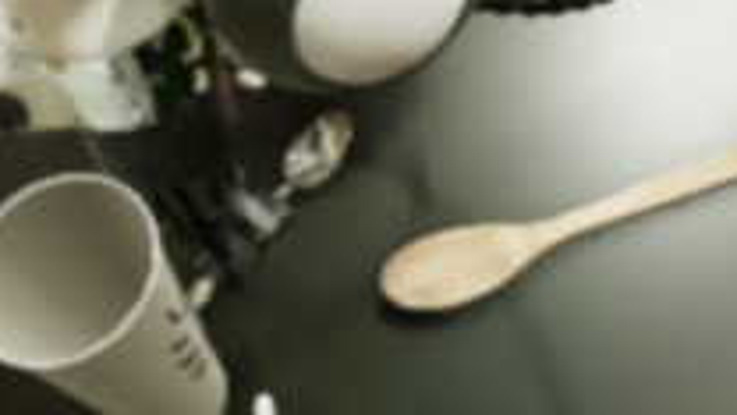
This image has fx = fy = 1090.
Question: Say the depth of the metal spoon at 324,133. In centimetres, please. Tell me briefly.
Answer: That's 70 cm.

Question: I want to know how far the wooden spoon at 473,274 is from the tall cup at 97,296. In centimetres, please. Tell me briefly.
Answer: Looks like 21 cm.

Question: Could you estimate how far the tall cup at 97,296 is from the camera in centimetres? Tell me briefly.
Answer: 58 cm or so.

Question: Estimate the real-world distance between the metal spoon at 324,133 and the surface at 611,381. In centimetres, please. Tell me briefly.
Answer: Roughly 24 cm in a straight line.

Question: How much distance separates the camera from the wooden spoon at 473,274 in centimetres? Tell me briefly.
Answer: The wooden spoon at 473,274 sits about 63 cm away.

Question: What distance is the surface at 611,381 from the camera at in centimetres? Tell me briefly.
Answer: It's about 59 cm away.

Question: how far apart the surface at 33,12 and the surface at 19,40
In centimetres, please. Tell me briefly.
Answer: About 2 cm, straight-line.

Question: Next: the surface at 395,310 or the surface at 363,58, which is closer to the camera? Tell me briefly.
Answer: It's the surface at 363,58.

